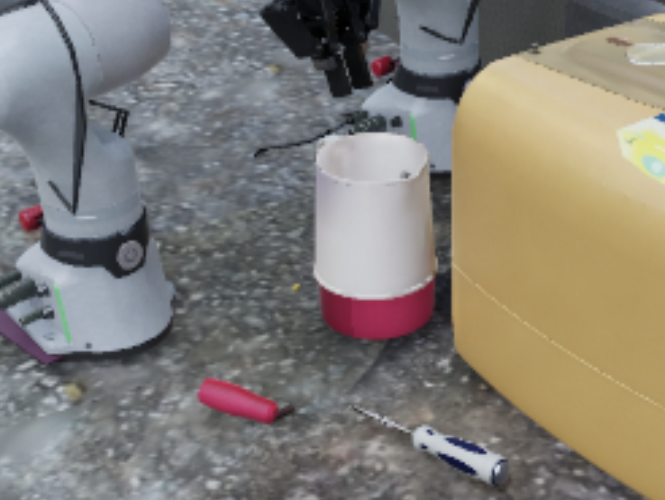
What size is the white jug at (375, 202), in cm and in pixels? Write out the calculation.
Physical size ≈ 20.5 cm
Opposite edges: (375, 133), (375, 300)
Apparent size = 300 - 133 = 167 px
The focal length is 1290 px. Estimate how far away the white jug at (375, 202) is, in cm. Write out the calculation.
Distance from the camera = focal length * physical size / apparent size = 1290 * 20.5 / 167 = 158.4 cm
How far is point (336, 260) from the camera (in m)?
1.49
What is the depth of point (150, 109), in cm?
214.6
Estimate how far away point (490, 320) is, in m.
1.38
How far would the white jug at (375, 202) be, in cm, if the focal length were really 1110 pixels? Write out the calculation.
Distance from the camera = focal length * physical size / apparent size = 1110 * 20.5 / 167 = 136.3 cm
